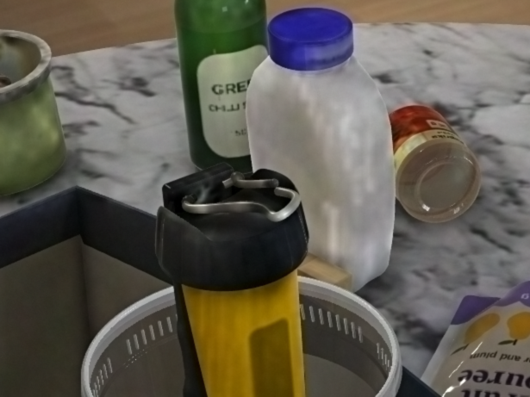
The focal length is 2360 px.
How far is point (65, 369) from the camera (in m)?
1.037
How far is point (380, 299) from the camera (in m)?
1.136
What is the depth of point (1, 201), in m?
1.244
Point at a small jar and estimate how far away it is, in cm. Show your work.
Pixel: (433, 176)
Endpoints: (433, 112), (441, 222)
Span in pixels = sqrt((441 - 433)^2 + (222 - 112)^2) = 110 px
Real span: about 5.8 cm
Depth = focal length * real span / span in pixels = 2360 * 5.8 / 110 = 124.4 cm
